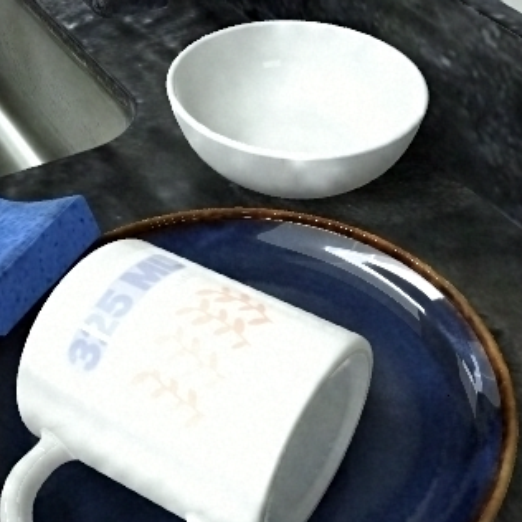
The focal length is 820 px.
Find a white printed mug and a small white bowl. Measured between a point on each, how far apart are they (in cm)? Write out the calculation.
White printed mug: pixel (255, 427), depth ≈ 24.3 cm
Small white bowl: pixel (317, 109), depth ≈ 49.5 cm
Difference across the image ≈ 15.1 cm
Depth difference = 49.5 - 24.3 = 25.2 cm
Distance = √(difference across the image² + depth difference²) = √(15.1² + 25.2²) = 29.4 cm
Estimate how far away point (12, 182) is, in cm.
44.0
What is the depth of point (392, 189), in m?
0.464
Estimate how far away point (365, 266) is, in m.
0.392
